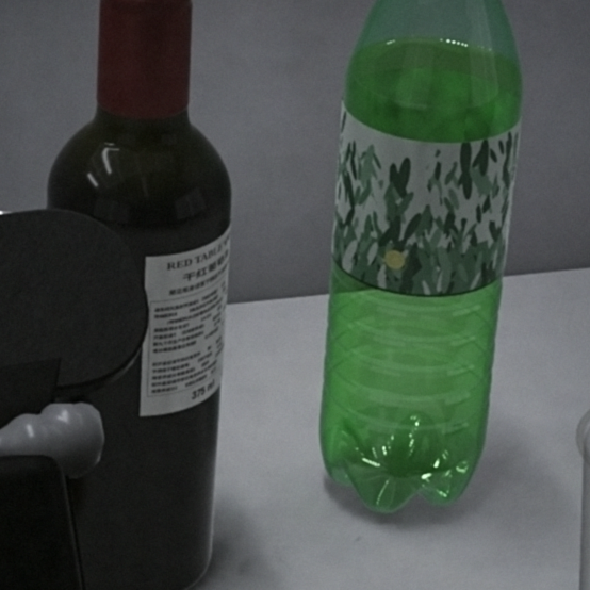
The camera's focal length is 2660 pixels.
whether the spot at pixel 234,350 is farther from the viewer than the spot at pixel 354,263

yes

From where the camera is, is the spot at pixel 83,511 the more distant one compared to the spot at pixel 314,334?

no

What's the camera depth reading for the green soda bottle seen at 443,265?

~35.9 inches

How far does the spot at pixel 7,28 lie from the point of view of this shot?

~40.1 inches

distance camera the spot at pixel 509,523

~38.3 inches

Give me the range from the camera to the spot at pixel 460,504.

~38.7 inches

